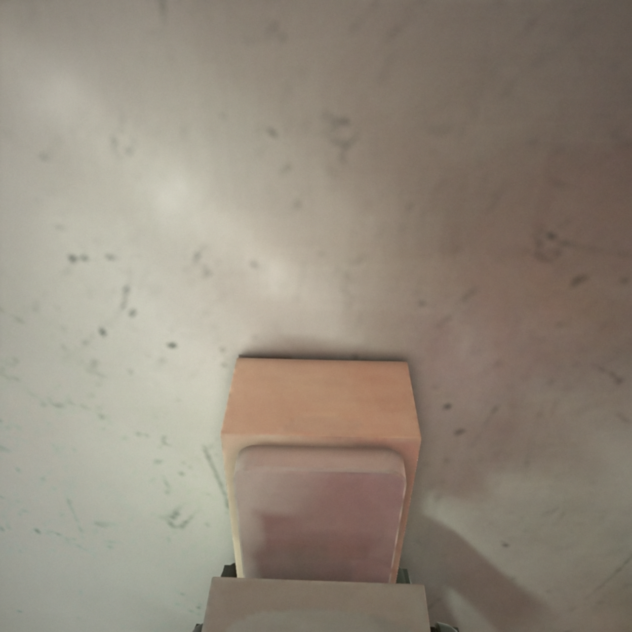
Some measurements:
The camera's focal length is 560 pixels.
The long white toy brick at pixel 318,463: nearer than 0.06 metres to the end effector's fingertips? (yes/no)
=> yes
